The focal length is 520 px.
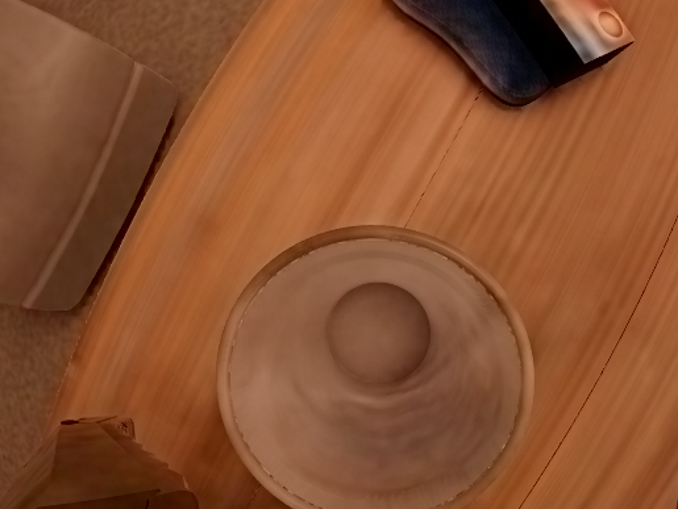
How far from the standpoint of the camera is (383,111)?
294 millimetres

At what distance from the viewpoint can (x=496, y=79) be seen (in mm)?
269

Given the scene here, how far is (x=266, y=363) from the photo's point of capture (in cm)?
20.1

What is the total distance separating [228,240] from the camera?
30.1 cm

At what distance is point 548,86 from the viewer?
270 millimetres

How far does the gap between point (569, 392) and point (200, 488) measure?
0.773ft

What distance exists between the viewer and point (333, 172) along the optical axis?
0.296 m

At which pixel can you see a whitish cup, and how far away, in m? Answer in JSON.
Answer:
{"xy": [328, 407], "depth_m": 0.240}

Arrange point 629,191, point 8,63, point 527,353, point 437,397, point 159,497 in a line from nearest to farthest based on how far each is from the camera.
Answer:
1. point 159,497
2. point 527,353
3. point 437,397
4. point 629,191
5. point 8,63

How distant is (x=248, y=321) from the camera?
176 millimetres

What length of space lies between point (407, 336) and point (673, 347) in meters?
0.170

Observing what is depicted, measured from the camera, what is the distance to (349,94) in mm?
296

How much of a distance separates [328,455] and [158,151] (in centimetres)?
67.6

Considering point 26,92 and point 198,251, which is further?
point 26,92

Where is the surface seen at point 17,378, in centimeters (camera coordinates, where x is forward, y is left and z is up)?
(79.3, 57.4, -21.9)

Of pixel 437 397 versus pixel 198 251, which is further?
pixel 198 251

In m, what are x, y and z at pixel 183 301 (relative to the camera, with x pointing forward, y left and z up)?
(0.304, 0.093, -0.028)

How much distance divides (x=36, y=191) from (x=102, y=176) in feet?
0.334
